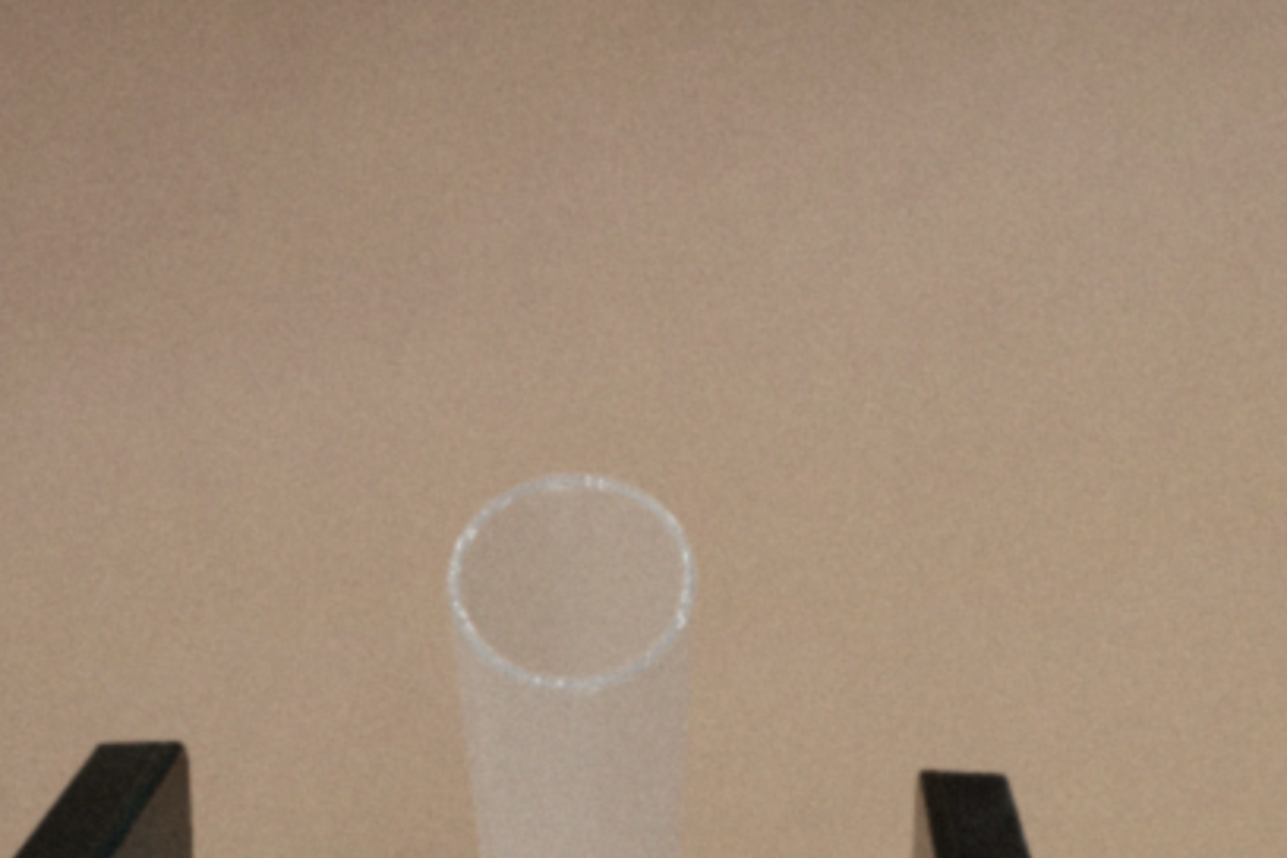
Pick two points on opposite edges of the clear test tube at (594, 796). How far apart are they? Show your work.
Real span ≈ 1.7 cm
Edge pixels: (473, 796), (684, 796)
Apparent span = 684 − 473 = 211 px
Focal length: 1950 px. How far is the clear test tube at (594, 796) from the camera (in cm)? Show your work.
Depth = focal length × real span / apparent span = 1950 × 1.7 / 211 = 15.7 cm
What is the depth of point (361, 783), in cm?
28.6
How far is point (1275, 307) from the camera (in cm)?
34.4
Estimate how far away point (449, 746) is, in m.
0.290
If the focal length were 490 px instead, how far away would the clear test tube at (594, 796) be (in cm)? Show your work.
Depth = focal length × real span / apparent span = 490 × 1.7 / 211 = 3.9 cm
